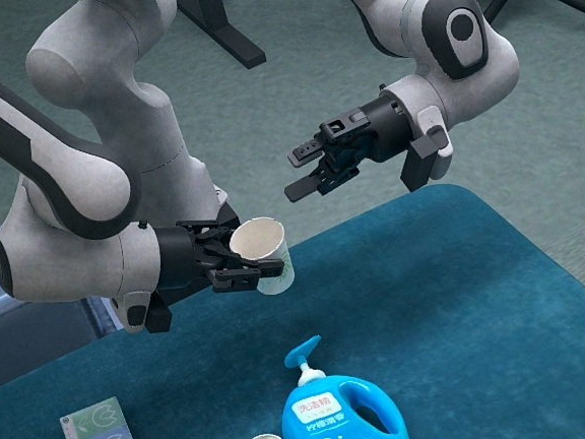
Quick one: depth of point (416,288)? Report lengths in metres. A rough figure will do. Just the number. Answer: 1.5
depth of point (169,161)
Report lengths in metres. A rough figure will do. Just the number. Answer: 1.6
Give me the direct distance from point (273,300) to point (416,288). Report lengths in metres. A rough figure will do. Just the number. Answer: 0.2
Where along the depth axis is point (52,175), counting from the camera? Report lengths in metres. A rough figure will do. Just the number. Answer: 1.1
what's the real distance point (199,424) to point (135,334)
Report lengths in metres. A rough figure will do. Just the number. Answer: 0.2
